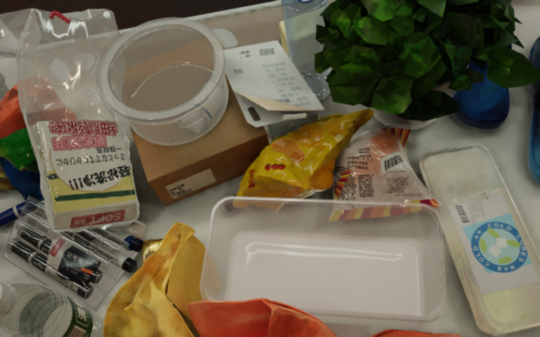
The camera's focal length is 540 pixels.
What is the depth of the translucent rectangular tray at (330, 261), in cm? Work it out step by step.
Actual span ≈ 27.9 cm
Edge pixels: (203, 257), (444, 266)
Span in the image = √((444 - 203)² + (266 - 257)²) = 241 px
Distance from the camera = focal length · actual span / span in the image = 540 · 27.9 / 241 = 62.5 cm
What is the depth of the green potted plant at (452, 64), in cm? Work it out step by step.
Actual span ≈ 23.9 cm
Edge pixels: (314, 64), (533, 64)
Span in the image = 533 - 314 = 219 px
Distance from the camera = focal length · actual span / span in the image = 540 · 23.9 / 219 = 58.9 cm
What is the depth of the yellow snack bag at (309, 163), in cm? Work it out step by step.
Actual span ≈ 8.9 cm
Edge pixels: (296, 130), (320, 191)
Span in the image = √((320 - 296)² + (191 - 130)²) = 66 px
Distance from the camera = focal length · actual span / span in the image = 540 · 8.9 / 66 = 72.8 cm
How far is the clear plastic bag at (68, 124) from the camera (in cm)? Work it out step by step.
Actual span ≈ 28.4 cm
Edge pixels: (56, 11), (81, 230)
Span in the image = √((81 - 56)² + (230 - 11)²) = 220 px
Distance from the camera = focal length · actual span / span in the image = 540 · 28.4 / 220 = 69.7 cm
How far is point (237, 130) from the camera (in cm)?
73.0
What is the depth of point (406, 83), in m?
0.61
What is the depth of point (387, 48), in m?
0.60
